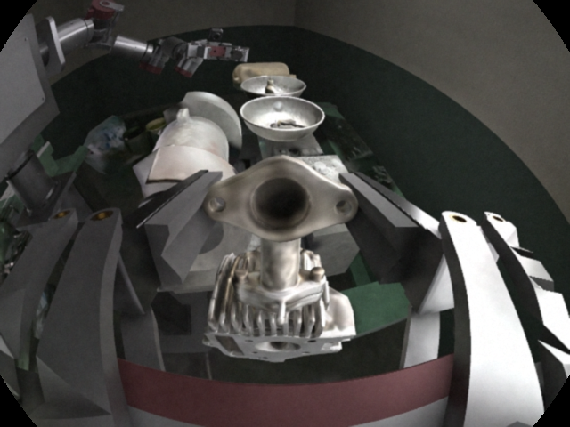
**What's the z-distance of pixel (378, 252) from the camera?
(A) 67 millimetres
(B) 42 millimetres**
(A) 67 millimetres

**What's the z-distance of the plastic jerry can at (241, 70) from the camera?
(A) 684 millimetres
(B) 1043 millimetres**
(B) 1043 millimetres

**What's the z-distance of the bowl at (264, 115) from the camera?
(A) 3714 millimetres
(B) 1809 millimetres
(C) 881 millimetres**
(C) 881 millimetres

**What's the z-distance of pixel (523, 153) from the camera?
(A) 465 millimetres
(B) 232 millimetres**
(A) 465 millimetres

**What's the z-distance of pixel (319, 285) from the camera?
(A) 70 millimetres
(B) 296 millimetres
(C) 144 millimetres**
(C) 144 millimetres

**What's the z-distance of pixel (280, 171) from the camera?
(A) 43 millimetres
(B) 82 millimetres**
(B) 82 millimetres

